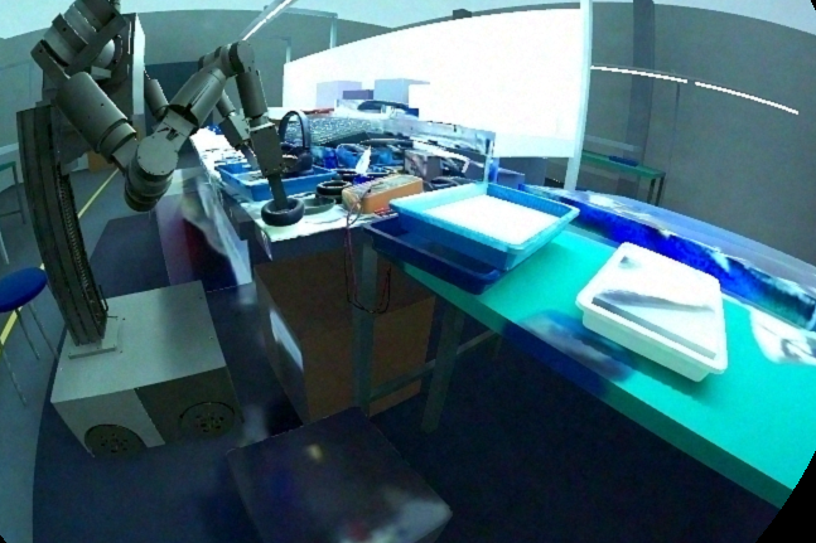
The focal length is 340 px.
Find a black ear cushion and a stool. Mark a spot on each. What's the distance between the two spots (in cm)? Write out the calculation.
Black ear cushion: pixel (298, 205), depth ≈ 62.3 cm
Stool: pixel (13, 290), depth ≈ 68.5 cm
Difference in the image plane ≈ 122.7 cm
Depth difference = 68.5 - 62.3 = 6.2 cm
Straight-line distance = √(difference in the image plane² + depth difference²) = √(122.7² + 6.2²) = 122.9 cm
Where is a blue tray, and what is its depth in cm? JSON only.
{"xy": [500, 219], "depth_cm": 59.8}
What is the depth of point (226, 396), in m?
0.837
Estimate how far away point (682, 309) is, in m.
0.328
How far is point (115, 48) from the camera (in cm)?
48.6
